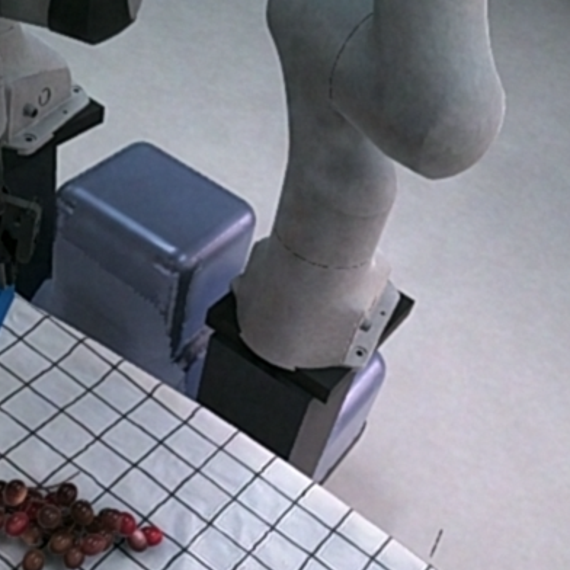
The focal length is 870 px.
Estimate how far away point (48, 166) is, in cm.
116.6
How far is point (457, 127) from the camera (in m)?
0.683
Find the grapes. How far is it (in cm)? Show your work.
Pixel: (115, 522)
Edge pixels: (66, 480), (76, 569)
Span in the image = √((76 − 66)² + (569 − 480)²) = 90 px
Real span ≈ 8.3 cm
Depth = focal length × real span ÷ span in the image = 870 × 8.3 ÷ 90 = 80.2 cm
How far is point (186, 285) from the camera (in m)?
1.053
